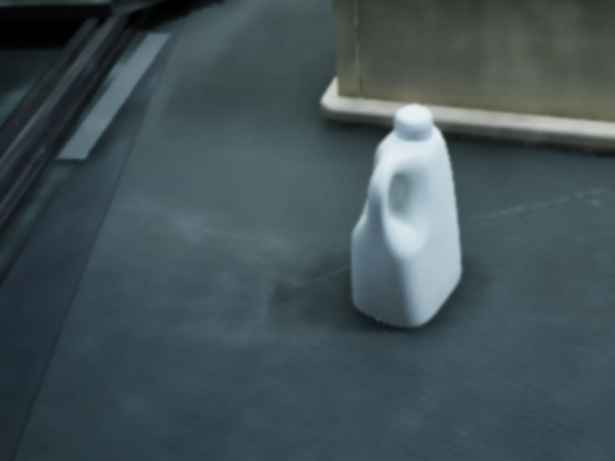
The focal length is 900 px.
what depth is the point at x=90, y=256 at
As far as I can tell, the point at x=90, y=256 is 35.2 cm from the camera.

How far away does the point at x=455, y=216 sit from the point where this was shot?
Seen from the camera, the point at x=455, y=216 lies at a depth of 30.7 cm.

Need depth of the small white detergent bottle near x=415, y=236 from the camera.
From the lens, the small white detergent bottle near x=415, y=236 is about 29.0 cm away.

Which is further off, the point at x=348, y=445 or the point at x=53, y=241?
Of the point at x=348, y=445 and the point at x=53, y=241, the one with the larger depth is the point at x=53, y=241.

Please tell me the depth of the point at x=556, y=224 as seen from the camera.
Measured from the camera, the point at x=556, y=224 is 34.3 cm away.

Of the two, the point at x=154, y=309 and the point at x=42, y=191, which is closest to the camera?
Between the point at x=154, y=309 and the point at x=42, y=191, the one more in the foreground is the point at x=154, y=309.

How far are the point at x=556, y=224 and the point at x=90, y=256 from each other?
The point at x=556, y=224 and the point at x=90, y=256 are 17.9 cm apart.

